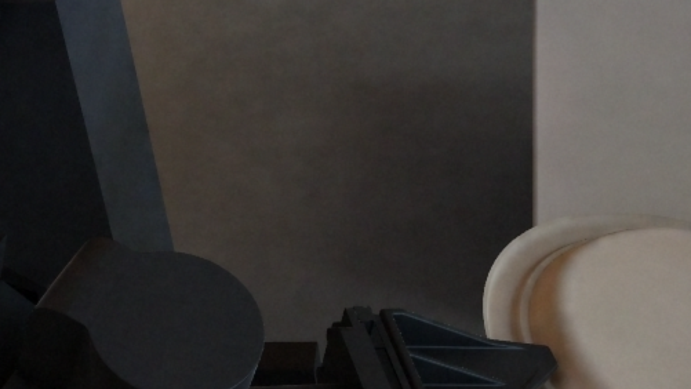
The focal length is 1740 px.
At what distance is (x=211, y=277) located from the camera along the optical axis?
1.839ft

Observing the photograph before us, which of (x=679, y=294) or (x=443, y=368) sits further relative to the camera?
(x=679, y=294)

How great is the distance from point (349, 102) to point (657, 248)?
1.469 metres

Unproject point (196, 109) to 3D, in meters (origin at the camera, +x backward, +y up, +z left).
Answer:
(-2.257, 0.110, 0.193)

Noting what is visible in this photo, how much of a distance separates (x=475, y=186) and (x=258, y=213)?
26.1cm

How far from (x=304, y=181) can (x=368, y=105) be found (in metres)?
0.163

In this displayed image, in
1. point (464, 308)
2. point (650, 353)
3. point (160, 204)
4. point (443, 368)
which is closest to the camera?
point (443, 368)

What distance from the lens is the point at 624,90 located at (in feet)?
3.207

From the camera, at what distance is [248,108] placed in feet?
7.375

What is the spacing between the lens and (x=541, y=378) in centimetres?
68.6

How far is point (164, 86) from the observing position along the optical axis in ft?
7.555

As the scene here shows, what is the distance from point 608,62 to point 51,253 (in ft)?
1.505

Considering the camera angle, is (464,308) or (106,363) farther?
(464,308)

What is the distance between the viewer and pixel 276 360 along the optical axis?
1.710 metres

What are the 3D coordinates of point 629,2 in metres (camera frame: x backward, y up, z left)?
(-1.042, 0.115, -0.170)

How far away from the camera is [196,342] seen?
543 millimetres

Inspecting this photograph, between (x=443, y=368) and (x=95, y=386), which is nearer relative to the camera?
(x=95, y=386)

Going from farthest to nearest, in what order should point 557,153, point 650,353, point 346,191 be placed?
point 346,191, point 557,153, point 650,353

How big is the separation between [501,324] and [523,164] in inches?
54.60

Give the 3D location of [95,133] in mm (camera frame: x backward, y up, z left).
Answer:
(-1199, 42, 172)

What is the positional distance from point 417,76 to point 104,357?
1754 mm

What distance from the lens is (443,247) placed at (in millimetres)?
2009

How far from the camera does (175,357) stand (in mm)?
537
